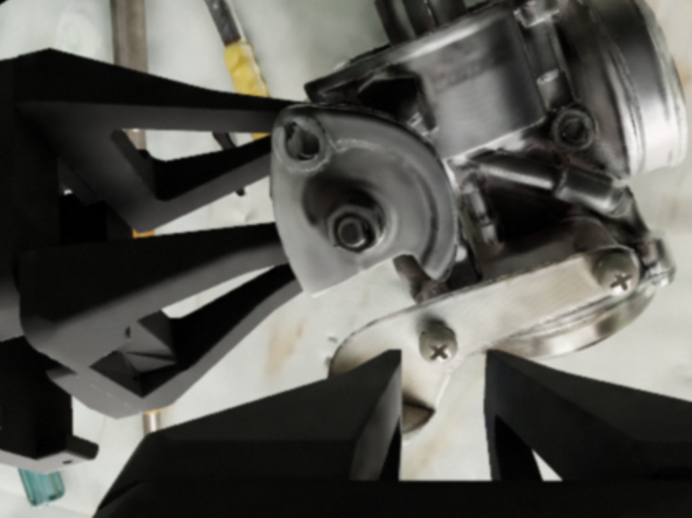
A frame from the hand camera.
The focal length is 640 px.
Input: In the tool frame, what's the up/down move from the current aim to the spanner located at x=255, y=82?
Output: 4.9 cm up.
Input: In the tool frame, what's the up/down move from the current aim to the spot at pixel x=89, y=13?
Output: 7.4 cm up.
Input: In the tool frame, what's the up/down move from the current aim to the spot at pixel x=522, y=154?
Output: 3.7 cm up.
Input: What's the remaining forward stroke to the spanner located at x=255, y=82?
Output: Around 12.7 cm.
